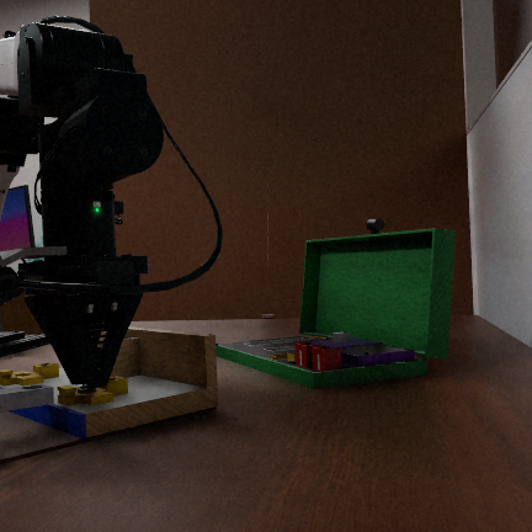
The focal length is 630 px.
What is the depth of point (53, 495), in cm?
35.4
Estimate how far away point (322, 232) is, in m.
1.330
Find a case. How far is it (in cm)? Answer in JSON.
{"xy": [338, 290], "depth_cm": 86.7}
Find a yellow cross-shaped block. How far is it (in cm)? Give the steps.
Position in the image: (115, 383)
Edge pixels: (58, 399), (128, 387)
Size in pixels = sqrt((128 - 58)**2 + (399 - 387)**2) = 71 px
Actual size ~ 5.9 cm
Distance = focal length * actual size / size in pixels = 630 * 5.9 / 71 = 52.4 cm
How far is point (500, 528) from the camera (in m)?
0.287
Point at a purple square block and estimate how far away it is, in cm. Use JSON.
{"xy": [351, 349], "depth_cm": 70.2}
